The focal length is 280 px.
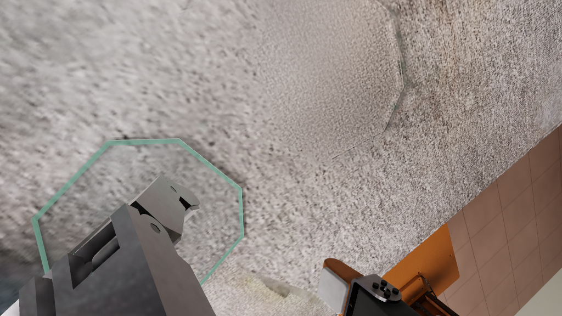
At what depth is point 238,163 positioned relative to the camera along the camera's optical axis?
253 millimetres

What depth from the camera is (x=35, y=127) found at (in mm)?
192

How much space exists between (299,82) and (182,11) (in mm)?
110

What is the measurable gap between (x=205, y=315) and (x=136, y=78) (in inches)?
7.21

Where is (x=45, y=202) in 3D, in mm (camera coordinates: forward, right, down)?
(205, -172, 33)

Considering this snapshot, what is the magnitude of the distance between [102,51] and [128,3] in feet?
0.124

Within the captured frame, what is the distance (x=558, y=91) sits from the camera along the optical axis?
41.4cm

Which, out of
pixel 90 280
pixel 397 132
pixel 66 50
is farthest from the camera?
pixel 397 132

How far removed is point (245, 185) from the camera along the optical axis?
0.261m

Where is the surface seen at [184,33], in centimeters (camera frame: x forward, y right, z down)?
(21.2, -7.3, -9.4)

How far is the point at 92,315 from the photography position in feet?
0.255

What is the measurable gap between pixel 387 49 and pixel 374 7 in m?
0.042

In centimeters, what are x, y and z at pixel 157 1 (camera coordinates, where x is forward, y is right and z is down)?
(20.1, -8.9, -11.2)

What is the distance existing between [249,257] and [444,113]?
279 millimetres

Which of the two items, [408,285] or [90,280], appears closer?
[90,280]

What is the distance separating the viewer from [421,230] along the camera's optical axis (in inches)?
14.64

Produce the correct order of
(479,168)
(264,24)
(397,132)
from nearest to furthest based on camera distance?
1. (264,24)
2. (397,132)
3. (479,168)

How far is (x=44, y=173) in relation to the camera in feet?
0.656

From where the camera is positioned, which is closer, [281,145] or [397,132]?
[281,145]

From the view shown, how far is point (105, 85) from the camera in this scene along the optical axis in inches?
7.92

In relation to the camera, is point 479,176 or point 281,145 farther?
point 479,176

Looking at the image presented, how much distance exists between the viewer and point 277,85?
0.250m

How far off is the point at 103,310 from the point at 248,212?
0.193 metres
